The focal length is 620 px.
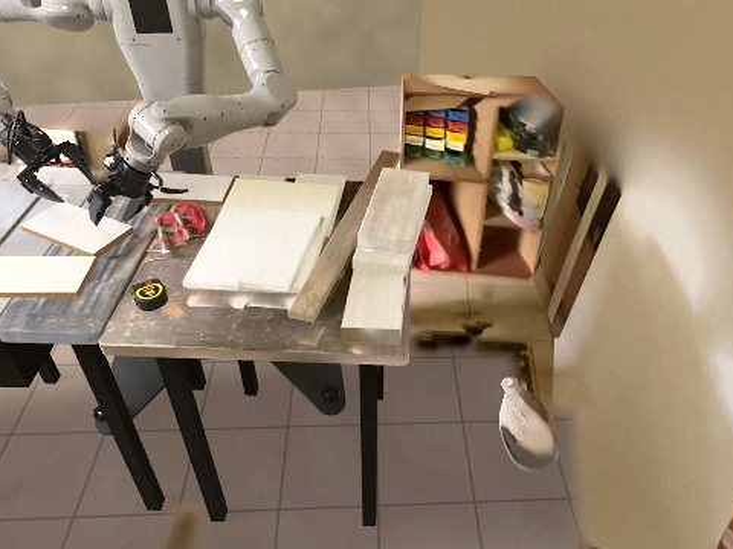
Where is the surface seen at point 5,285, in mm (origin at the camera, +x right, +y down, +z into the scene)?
(-775, 25, 1391)

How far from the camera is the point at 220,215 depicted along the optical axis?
154.2 centimetres

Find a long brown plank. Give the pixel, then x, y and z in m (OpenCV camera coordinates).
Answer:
(335, 252), at (-0.072, -0.051, 1.421)

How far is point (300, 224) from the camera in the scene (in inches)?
59.56

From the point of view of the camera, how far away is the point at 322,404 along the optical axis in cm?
212.9

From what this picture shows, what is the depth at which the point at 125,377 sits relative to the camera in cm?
223.5

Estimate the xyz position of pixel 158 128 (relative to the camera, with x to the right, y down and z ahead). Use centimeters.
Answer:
(-43.0, -30.1, 131.2)

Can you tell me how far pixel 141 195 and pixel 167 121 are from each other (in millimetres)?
196

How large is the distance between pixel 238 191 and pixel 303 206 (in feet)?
0.610

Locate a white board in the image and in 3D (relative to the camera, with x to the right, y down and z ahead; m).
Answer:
(83, 237), at (-0.672, -0.089, 1.523)

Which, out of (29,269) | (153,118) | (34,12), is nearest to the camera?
(153,118)

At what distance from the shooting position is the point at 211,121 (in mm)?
1383

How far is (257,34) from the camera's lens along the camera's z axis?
1.545 metres

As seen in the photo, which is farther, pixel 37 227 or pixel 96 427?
pixel 96 427

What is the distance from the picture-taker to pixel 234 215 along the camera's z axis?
1542 mm

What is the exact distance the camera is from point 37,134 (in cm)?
144.6

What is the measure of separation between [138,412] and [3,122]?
105.6 centimetres

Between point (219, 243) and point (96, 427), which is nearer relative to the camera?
point (219, 243)

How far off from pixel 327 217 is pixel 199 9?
0.609m
